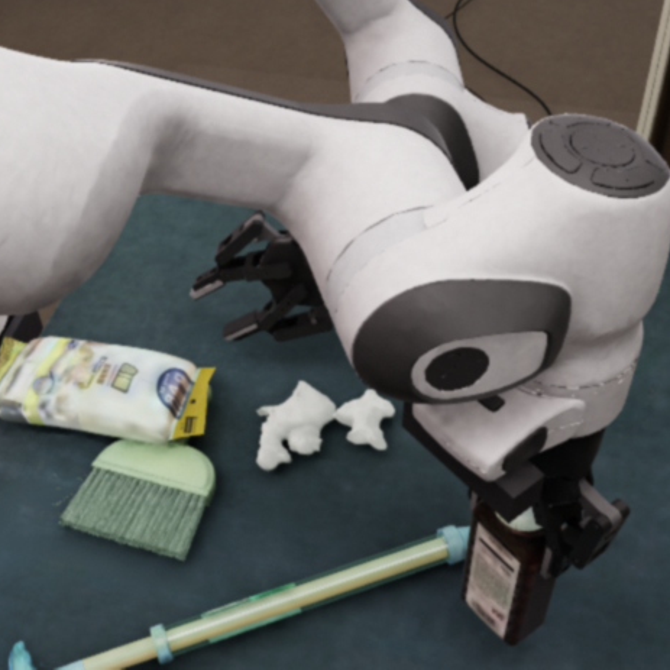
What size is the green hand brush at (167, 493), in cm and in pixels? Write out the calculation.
True size: about 11.5 cm
Endpoints: (92, 471), (208, 505)
Size in pixels = sqrt((208 - 92)^2 + (505 - 471)^2) = 121 px
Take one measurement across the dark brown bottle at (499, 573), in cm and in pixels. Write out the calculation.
True size: about 7.1 cm
Endpoints: (463, 568), (555, 582)
Size in pixels = sqrt((555 - 463)^2 + (582 - 568)^2) = 93 px
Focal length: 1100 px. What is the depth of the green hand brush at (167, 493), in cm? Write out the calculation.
Distance = focal length * true size / size in pixels = 1100 * 11.5 / 121 = 104.5 cm
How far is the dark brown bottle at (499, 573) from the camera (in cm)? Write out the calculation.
Distance = focal length * true size / size in pixels = 1100 * 7.1 / 93 = 84.0 cm
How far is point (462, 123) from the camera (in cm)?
87.5
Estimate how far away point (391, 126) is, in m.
0.603
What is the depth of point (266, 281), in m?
1.031
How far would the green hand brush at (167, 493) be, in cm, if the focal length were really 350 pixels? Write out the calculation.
Distance = focal length * true size / size in pixels = 350 * 11.5 / 121 = 33.3 cm
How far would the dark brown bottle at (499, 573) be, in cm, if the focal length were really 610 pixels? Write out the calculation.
Distance = focal length * true size / size in pixels = 610 * 7.1 / 93 = 46.6 cm
